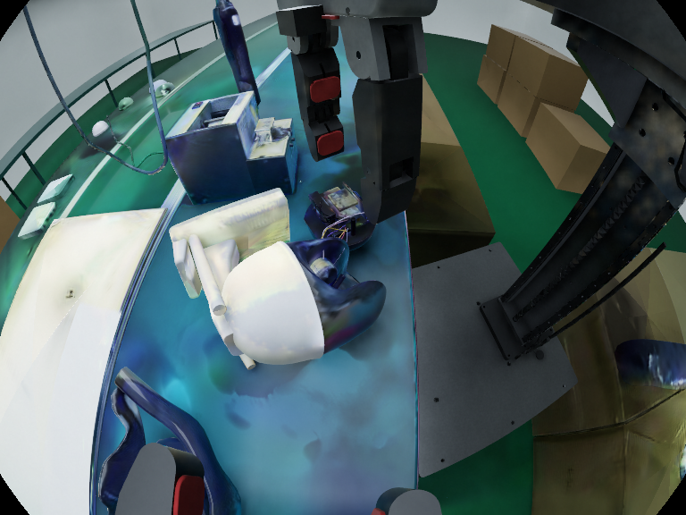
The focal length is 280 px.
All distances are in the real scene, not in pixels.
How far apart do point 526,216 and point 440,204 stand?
32.93 inches

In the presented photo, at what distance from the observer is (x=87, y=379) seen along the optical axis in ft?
0.843

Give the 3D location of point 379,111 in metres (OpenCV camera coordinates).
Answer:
(0.024, -0.096, 0.166)

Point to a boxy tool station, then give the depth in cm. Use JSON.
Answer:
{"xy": [236, 150], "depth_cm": 37.3}

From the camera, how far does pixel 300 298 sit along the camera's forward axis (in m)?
0.212

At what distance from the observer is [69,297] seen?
0.333 meters

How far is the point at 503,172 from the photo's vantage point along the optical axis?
167.8 cm

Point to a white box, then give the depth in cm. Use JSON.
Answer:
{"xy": [59, 184], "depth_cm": 55.4}

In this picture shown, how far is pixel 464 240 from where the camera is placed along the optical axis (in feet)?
3.293

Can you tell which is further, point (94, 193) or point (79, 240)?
point (94, 193)

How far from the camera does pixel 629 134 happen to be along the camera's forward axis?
198 mm

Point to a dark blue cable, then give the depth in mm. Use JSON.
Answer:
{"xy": [153, 173], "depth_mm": 374}

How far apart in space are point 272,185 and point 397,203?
0.849 ft

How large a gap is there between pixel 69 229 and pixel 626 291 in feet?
5.333

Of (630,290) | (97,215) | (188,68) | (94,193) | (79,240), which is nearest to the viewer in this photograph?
(79,240)

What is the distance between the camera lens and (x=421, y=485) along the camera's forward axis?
2.398 ft

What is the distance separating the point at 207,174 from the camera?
1.323 feet

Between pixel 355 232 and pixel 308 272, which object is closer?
pixel 308 272

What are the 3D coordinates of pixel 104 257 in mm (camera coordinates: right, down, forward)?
(-435, 1, 381)

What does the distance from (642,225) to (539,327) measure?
12.90 inches
